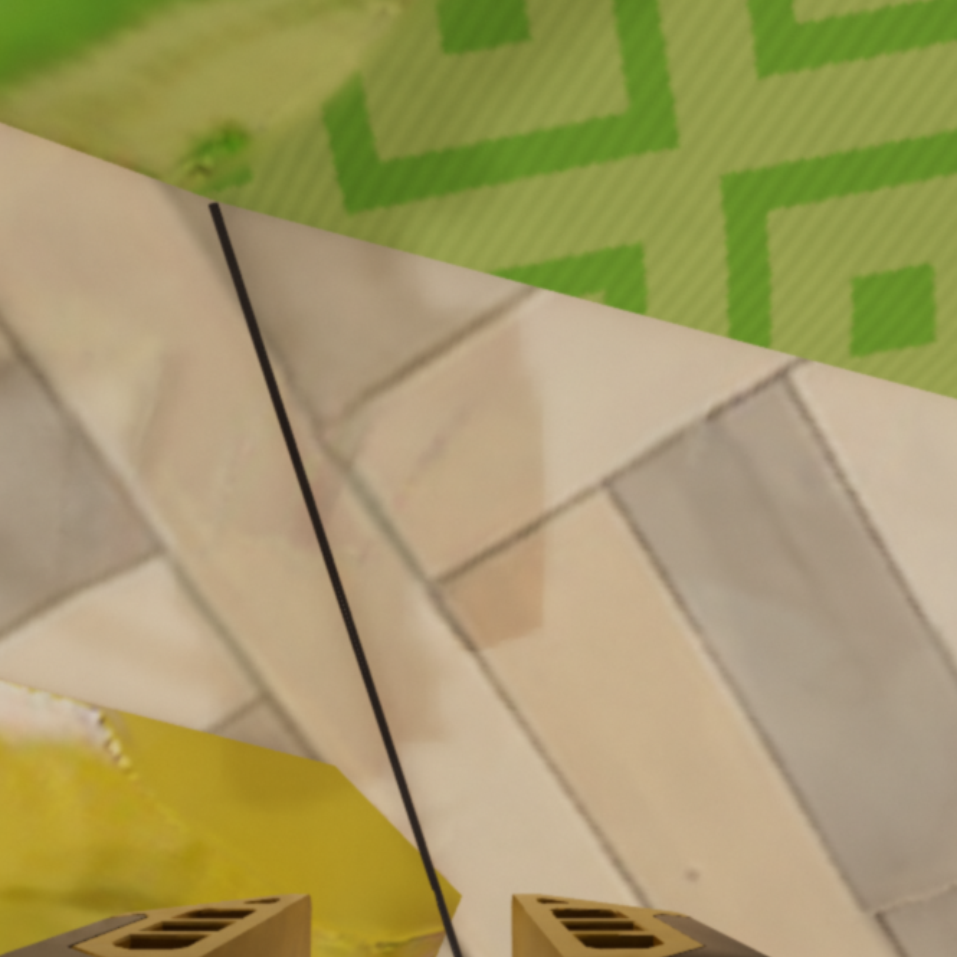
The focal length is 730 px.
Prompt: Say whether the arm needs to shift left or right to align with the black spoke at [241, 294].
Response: Looks like left.

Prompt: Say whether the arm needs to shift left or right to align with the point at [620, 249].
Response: Looks like right.

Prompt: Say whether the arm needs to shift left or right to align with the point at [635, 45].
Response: Looks like right.

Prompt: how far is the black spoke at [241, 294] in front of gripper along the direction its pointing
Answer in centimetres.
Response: Looks like 3.0 centimetres.

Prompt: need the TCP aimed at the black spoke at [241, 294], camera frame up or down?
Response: Up, in its own frame.

